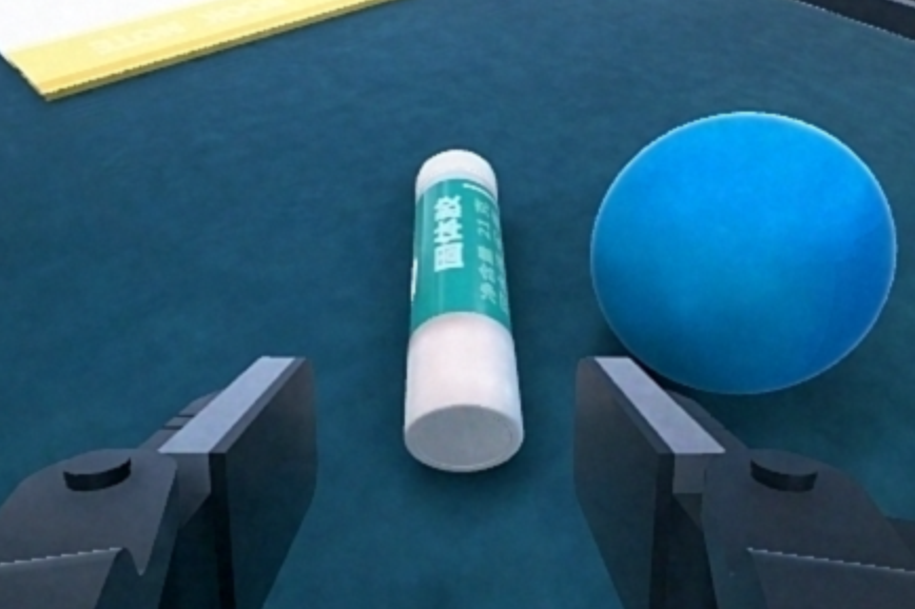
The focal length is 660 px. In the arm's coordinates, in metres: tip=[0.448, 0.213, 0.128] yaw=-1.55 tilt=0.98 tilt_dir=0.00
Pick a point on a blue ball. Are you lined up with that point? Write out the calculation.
Blue ball: at (753, 293)
Spot straight below the gripper: (440, 582)
Gap right in the picture ≈ 0.059 m
Gap up in the picture ≈ 0.035 m
Picture right, in the arm's axes = (cos(yaw), sin(yaw)) = (cos(-1.55), sin(-1.55)) = (0.021, -1.000)
Picture up, in the arm's axes = (-sin(yaw), cos(yaw)) = (1.000, 0.021)
Move = gap right × picture right + gap up × picture up = 0.059 × (0.021, -1.000) + 0.035 × (1.000, 0.021) = (0.036, -0.058) m
Goal = tip + move = (0.448, 0.213) + (0.036, -0.058) = (0.484, 0.155) m
Length of the move = √(0.036² + (-0.058)²) = 0.068 m
Lined up (within 0.02 m)? 0.068 ≥ 0.02, so no
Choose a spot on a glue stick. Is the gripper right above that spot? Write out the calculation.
Glue stick: at (464, 270)
Spot straight below the gripper: (440, 582)
Gap right in the picture ≈ 0.005 m
Gap up in the picture ≈ 0.064 m
Picture right, in the arm's axes = (cos(yaw), sin(yaw)) = (cos(-1.55), sin(-1.55)) = (0.021, -1.000)
Picture up, in the arm's axes = (-sin(yaw), cos(yaw)) = (1.000, 0.021)
Move = gap right × picture right + gap up × picture up = 0.005 × (0.021, -1.000) + 0.064 × (1.000, 0.021) = (0.064, -0.004) m
Goal = tip + move = (0.448, 0.213) + (0.064, -0.004) = (0.512, 0.209) m
Length of the move = √(0.064² + (-0.004)²) = 0.064 m
Lined up (within 0.02 m)? 0.064 ≥ 0.02, so no
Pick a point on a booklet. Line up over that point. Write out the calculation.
Booklet: at (203, 11)
Spot straight below the gripper: (440, 582)
Gap right in the picture ≈ -0.117 m
Gap up in the picture ≈ 0.274 m
Picture right, in the arm's axes = (cos(yaw), sin(yaw)) = (cos(-1.55), sin(-1.55)) = (0.021, -1.000)
Picture up, in the arm's axes = (-sin(yaw), cos(yaw)) = (1.000, 0.021)
Move = gap right × picture right + gap up × picture up = -0.117 × (0.021, -1.000) + 0.274 × (1.000, 0.021) = (0.272, 0.123) m
Goal = tip + move = (0.448, 0.213) + (0.272, 0.123) = (0.720, 0.336) m
Length of the move = √(0.272² + 0.123²) = 0.299 m
Lined up already (within 0.02 m)? 0.299 ≥ 0.02, so no
